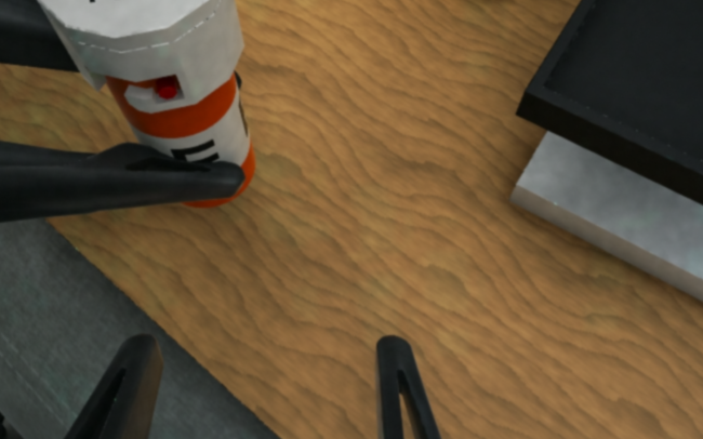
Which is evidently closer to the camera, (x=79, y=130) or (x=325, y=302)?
(x=325, y=302)

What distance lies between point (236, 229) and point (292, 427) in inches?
2.45

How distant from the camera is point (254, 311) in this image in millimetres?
180

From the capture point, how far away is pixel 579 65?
0.136 metres

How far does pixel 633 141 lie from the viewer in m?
0.123

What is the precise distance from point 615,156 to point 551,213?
0.059 m

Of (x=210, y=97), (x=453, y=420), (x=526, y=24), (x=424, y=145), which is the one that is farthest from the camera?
(x=526, y=24)

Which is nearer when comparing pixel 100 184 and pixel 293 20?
pixel 100 184

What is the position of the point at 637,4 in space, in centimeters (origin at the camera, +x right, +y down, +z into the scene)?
(6.6, -4.9, 14.3)

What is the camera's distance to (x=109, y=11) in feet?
0.331

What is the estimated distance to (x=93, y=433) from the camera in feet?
0.305

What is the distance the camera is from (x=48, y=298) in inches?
9.27

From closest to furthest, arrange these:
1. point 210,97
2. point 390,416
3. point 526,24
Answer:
point 390,416, point 210,97, point 526,24

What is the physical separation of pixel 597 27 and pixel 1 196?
0.432ft

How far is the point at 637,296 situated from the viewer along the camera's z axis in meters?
0.182

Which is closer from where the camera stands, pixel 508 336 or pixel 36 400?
pixel 508 336

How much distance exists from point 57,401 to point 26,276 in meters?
0.050

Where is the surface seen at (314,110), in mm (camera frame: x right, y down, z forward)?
(-13, -37, 211)

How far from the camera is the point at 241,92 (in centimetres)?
21.4

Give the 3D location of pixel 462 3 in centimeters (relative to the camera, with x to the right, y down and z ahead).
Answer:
(4.1, -8.0, 23.1)

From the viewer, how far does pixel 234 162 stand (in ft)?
0.492

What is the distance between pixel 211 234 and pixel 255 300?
2.6cm

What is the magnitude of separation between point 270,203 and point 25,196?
0.082m
